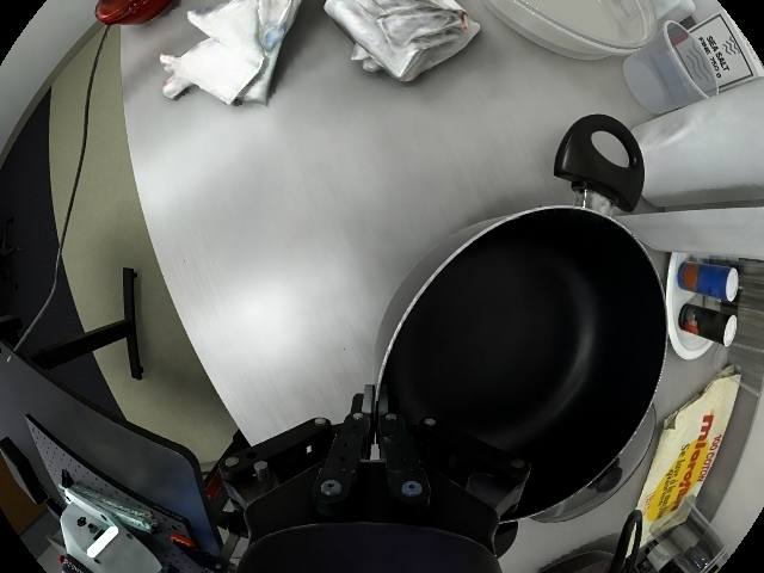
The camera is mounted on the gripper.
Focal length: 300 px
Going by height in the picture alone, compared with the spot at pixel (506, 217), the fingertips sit lower.
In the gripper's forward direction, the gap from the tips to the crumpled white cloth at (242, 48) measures 71 millimeters.
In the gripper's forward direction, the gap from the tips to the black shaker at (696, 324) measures 66 millimeters.
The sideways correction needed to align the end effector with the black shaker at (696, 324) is 425 millimeters right.
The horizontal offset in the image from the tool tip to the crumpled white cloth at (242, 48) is 136 millimeters left.
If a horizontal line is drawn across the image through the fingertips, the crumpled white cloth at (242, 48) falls above it.
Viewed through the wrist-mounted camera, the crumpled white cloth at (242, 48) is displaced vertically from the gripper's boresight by 303 millimeters up.
